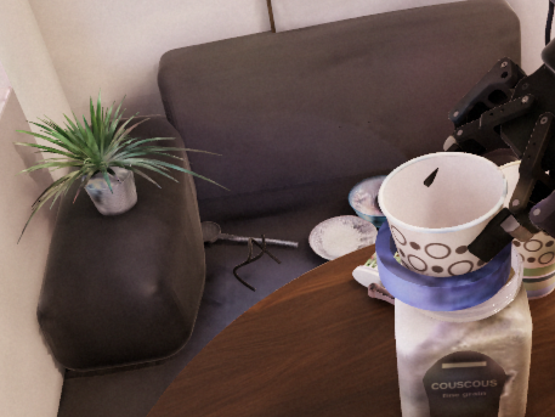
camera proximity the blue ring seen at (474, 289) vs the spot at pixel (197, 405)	the blue ring seen at (474, 289)
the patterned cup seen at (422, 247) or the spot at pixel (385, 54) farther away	the spot at pixel (385, 54)
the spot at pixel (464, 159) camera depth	53 centimeters
